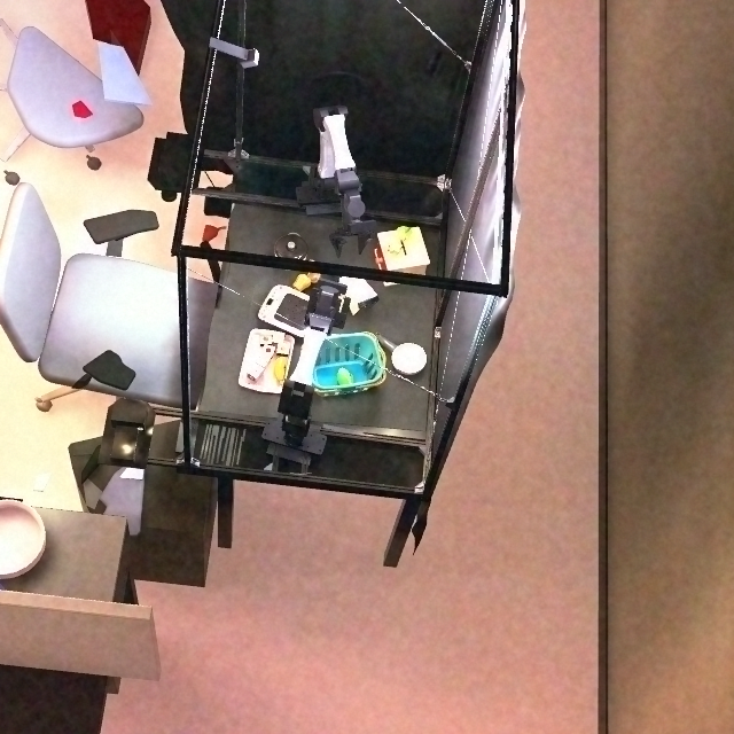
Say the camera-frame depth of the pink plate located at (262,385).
Approximately 4.27 m
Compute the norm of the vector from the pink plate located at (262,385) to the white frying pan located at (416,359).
Approximately 0.52 m
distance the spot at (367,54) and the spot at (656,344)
Approximately 1.40 m
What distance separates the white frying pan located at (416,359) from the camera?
Approximately 4.37 m
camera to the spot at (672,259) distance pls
Approximately 4.45 m
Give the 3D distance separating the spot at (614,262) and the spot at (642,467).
Approximately 1.11 m
